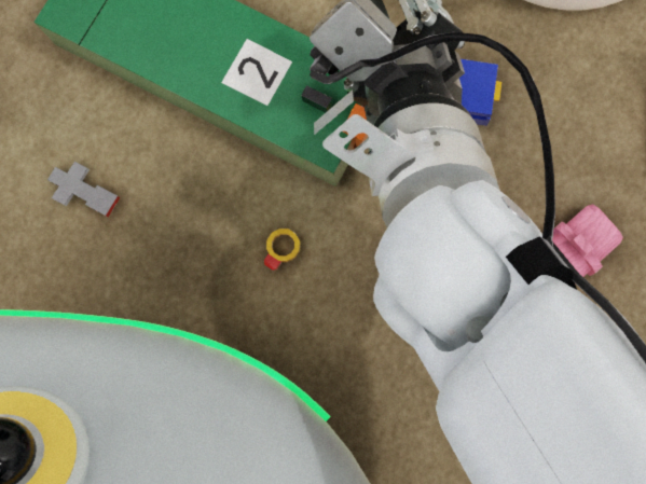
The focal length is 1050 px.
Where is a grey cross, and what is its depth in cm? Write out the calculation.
Pixel: (76, 184)
Edge pixels: (51, 172), (113, 209)
Span in pixels = √((113 - 51)² + (209 - 172)²) = 72 px
True span ≈ 5.7 cm
Depth = focal length · true span / span in pixels = 1050 · 5.7 / 72 = 83.1 cm
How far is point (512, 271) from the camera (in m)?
0.562
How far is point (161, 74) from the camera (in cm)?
80.5
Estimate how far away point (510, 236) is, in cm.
57.4
